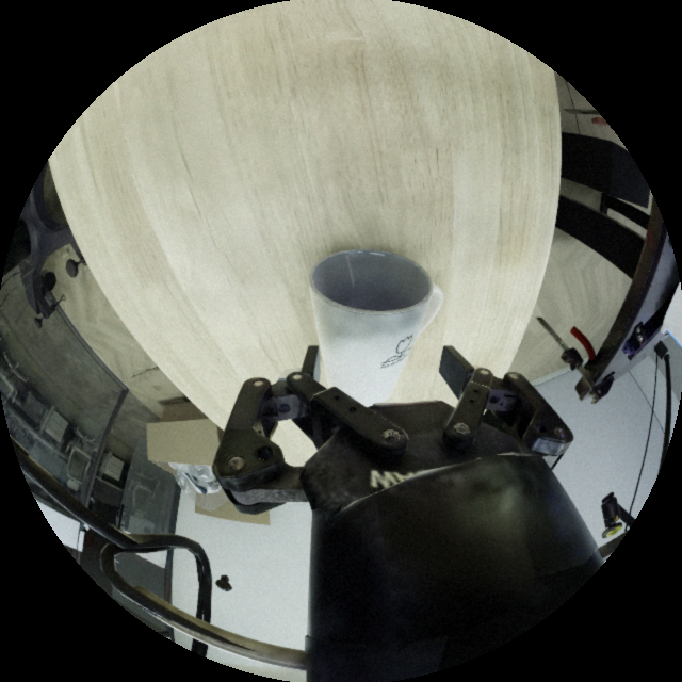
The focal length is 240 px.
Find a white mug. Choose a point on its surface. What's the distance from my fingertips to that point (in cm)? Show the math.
Where the fingertips would meet: pixel (380, 350), depth ≈ 17.0 cm
White mug: pixel (376, 346), depth ≈ 14.6 cm
Ahead = object depth − fingertip depth = 14.6 − 17.0 = -2.4 cm
Right of the fingertips ≈ -0.6 cm
Down from the fingertips ≈ -0.3 cm
Total distance = √(ahead² + right² + down²) = √((-2.4)² + (-0.6)² + (-0.3)²) = 2.5 cm
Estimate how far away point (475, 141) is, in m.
0.12
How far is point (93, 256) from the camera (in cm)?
14.3
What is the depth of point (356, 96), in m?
0.10
